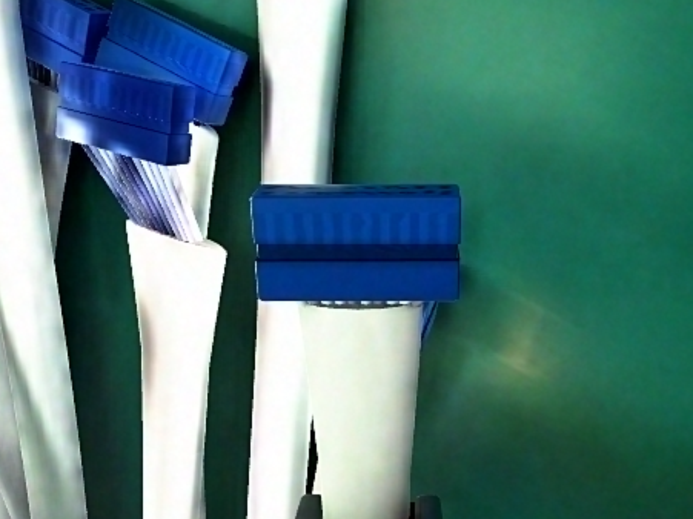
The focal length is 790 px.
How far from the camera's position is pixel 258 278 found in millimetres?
108

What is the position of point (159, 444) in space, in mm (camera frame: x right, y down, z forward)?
(-39, 39, 169)

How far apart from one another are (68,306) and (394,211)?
4.83 inches

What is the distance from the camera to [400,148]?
15.7cm

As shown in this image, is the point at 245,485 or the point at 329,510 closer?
the point at 329,510

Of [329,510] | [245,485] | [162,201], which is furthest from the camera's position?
[245,485]

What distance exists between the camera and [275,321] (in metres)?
0.164

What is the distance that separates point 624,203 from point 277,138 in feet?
0.219

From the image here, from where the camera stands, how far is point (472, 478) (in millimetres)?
178

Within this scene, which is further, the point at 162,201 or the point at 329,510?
the point at 162,201

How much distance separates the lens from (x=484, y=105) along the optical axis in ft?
0.485

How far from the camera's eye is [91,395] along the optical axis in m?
0.208

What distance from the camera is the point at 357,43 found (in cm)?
15.2

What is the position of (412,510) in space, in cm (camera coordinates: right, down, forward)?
(1.1, 4.0, 12.5)

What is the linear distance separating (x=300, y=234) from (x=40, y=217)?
8.6 cm

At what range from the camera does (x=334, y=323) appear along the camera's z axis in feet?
0.358

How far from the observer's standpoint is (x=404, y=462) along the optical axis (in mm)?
118

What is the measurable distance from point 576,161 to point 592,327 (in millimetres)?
34

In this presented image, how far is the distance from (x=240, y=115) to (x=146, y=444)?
0.072 m

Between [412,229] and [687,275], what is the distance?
70 mm

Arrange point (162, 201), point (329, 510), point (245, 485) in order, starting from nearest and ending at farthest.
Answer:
point (329, 510) → point (162, 201) → point (245, 485)

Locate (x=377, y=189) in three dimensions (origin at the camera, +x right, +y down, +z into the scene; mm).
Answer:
(4, -9, 106)
